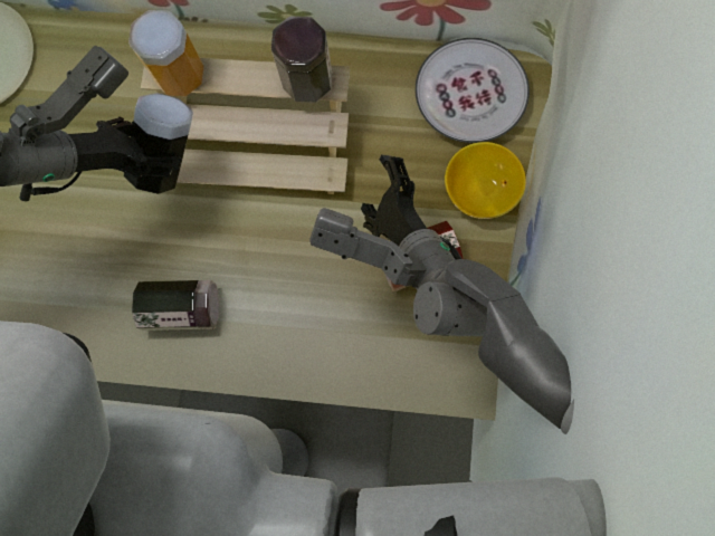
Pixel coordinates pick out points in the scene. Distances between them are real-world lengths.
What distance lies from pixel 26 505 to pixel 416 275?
0.54m

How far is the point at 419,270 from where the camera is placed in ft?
2.62

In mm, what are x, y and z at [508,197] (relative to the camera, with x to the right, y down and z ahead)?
(235, -110, 1092)

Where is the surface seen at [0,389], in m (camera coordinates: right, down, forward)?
(-0.170, 0.058, 0.335)

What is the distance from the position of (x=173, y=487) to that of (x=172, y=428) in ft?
0.14

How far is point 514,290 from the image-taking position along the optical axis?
0.75 m

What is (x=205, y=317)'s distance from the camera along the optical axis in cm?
102.4

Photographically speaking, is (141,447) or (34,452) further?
(141,447)

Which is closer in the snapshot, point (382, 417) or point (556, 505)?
point (556, 505)

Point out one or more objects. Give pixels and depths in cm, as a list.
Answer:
- white printed plate [457, 86]: 114.3 cm
- dark jam jar [164, 306]: 102.1 cm
- yellow bowl [494, 187]: 111.0 cm
- wooden tiered shelf [314, 171]: 108.6 cm
- orange jam jar [172, 83]: 98.6 cm

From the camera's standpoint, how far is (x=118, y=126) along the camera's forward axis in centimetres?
91.0

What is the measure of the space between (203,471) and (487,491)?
0.21 m

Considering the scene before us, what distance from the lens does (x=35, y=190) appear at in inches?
32.42

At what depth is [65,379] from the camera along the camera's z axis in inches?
14.28

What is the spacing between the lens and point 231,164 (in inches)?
43.03

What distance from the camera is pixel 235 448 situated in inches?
19.81

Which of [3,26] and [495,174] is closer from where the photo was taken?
[495,174]

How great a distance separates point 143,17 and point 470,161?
519 mm
